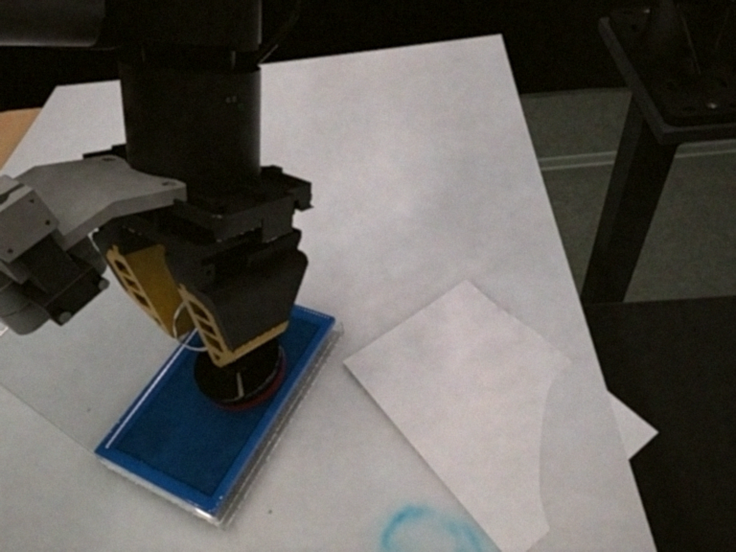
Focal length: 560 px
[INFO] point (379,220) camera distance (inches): 17.0
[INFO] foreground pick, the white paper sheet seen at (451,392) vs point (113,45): point (113,45)
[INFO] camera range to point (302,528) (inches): 11.4
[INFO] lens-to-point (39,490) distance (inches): 12.6
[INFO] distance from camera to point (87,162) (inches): 9.2
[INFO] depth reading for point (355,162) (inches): 19.0
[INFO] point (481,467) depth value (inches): 11.7
